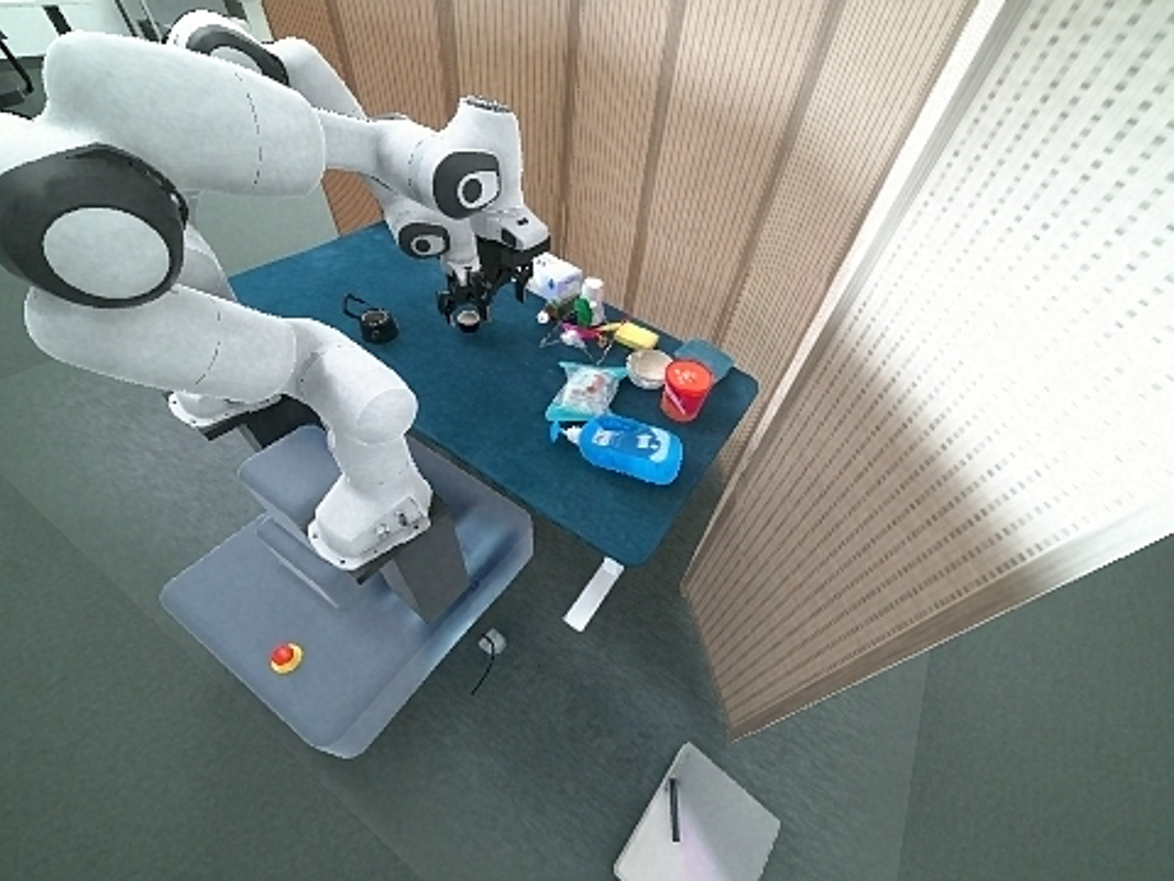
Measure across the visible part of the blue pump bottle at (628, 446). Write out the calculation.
Real size ≈ 23.2 cm
Endpoints: (580, 431), (679, 462)
Apparent size = √((679 - 580)² + (462 - 431)²) = 104 px
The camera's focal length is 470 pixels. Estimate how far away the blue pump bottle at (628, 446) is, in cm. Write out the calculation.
Distance = focal length × real size / apparent size = 470 × 23.2 / 104 = 104.8 cm
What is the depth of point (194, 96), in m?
0.38
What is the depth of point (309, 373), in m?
0.63
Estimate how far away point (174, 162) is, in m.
0.39
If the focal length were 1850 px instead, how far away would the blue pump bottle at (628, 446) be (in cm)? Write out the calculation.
Distance = focal length × real size / apparent size = 1850 × 23.2 / 104 = 412.7 cm
